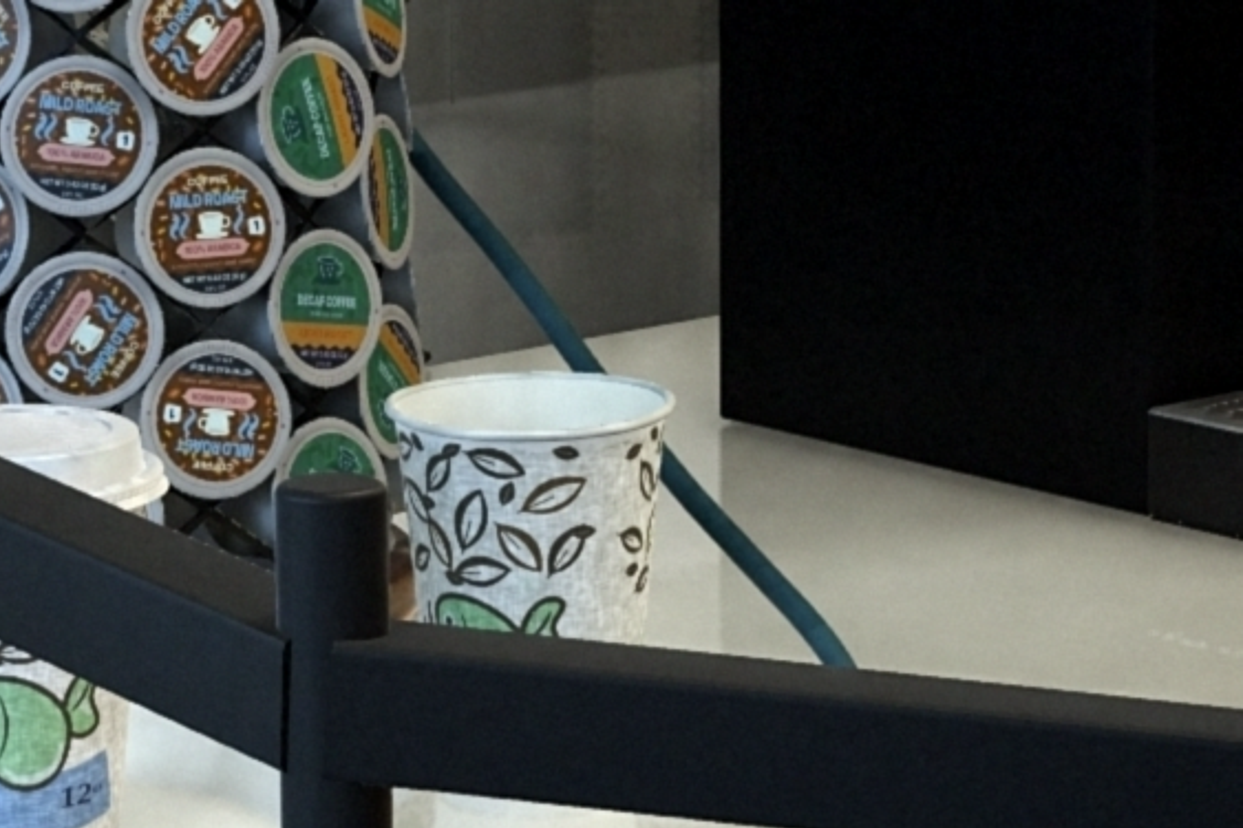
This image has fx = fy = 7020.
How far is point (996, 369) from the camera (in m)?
2.49
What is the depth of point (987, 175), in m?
2.48
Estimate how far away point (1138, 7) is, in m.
2.40
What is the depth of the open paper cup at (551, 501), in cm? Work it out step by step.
Real span ≈ 7.6 cm
Edges: (404, 486), (655, 513)
Span in the image = sqrt((655 - 404)^2 + (513 - 486)^2) = 252 px
Depth = focal length * real span / span in the image = 7020 * 7.6 / 252 = 211.7 cm
